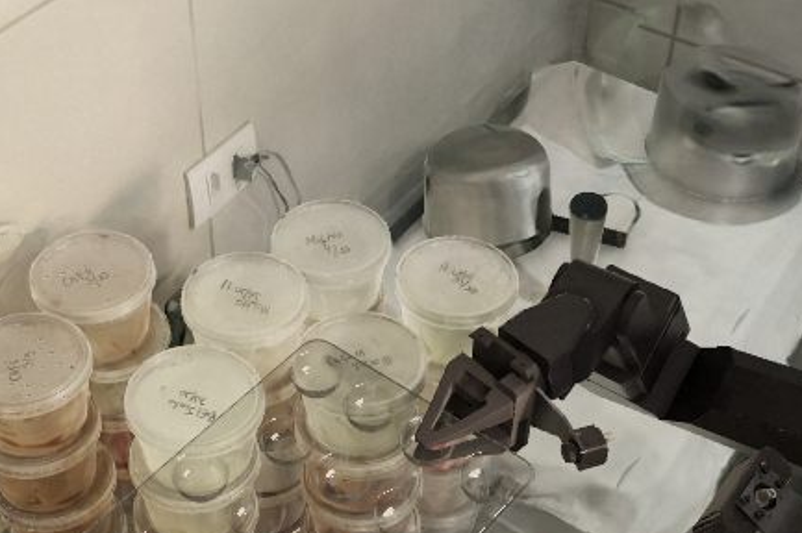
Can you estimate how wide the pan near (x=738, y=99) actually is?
21 cm.

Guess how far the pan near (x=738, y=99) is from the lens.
200 cm.

